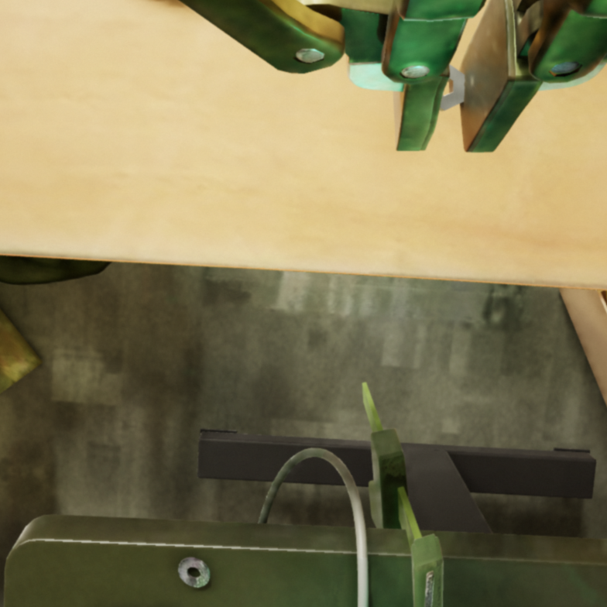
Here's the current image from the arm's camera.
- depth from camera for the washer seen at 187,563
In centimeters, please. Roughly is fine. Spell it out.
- Thirty-three centimetres
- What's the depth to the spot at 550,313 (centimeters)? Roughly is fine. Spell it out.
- One hundred ten centimetres
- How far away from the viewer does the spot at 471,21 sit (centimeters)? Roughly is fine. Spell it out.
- Twenty-two centimetres
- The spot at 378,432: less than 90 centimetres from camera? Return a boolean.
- True
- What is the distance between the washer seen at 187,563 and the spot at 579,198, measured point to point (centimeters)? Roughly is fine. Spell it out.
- Twenty-three centimetres
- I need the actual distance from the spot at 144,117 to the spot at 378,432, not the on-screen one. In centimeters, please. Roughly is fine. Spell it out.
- Twenty-six centimetres
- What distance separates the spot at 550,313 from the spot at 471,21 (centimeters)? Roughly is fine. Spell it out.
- Ninety-five centimetres
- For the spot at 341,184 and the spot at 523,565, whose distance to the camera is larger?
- The spot at 523,565
